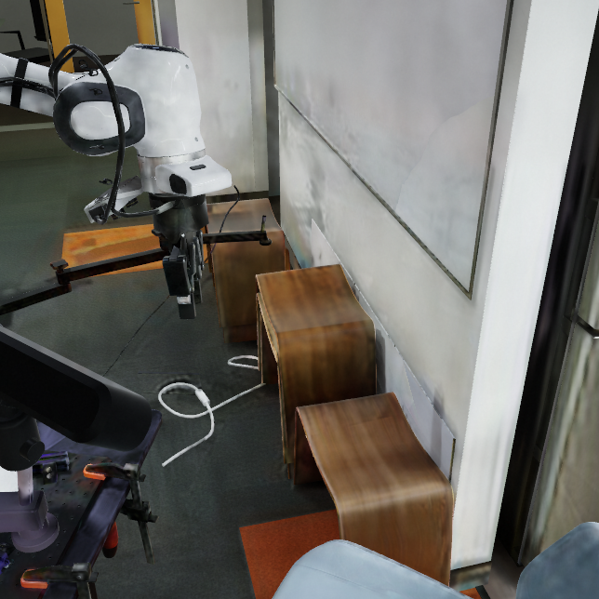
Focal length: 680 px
the spot at 474,515 camera depth (m): 1.81
the wooden stool at 407,527–the spot at 263,557 distance (m): 0.51
the spot at 574,39 z-depth (m): 1.23
estimated depth of the wooden stool at 407,527 (m): 1.75
nearer to lens (the spot at 358,550 / the spot at 339,36): spot at 358,550
more distant of the spot at 98,549 / the spot at 394,510: spot at 394,510
the spot at 263,557 camera depth (m): 2.04
